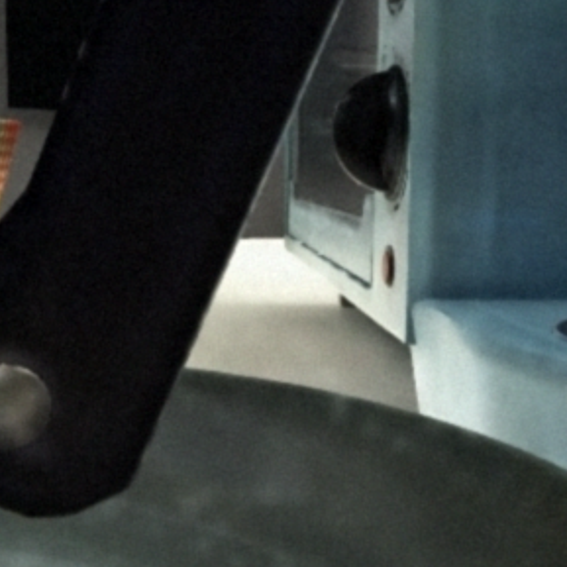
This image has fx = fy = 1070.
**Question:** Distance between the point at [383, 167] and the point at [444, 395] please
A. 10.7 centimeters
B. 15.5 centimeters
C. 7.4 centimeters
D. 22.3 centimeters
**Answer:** C.

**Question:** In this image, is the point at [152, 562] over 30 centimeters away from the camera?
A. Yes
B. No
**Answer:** B.

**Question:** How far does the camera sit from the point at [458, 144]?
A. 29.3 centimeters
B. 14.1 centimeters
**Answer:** A.

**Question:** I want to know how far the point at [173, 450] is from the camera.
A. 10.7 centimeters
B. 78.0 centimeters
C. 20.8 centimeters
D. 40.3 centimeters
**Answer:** C.

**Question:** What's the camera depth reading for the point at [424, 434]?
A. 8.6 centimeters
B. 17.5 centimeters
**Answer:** B.

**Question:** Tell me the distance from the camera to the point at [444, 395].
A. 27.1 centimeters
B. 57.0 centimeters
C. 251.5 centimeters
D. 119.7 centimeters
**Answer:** A.

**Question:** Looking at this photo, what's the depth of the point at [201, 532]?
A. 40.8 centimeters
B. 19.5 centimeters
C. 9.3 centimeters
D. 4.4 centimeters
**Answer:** B.

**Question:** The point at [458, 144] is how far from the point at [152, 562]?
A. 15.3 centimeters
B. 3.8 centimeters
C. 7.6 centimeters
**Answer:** A.

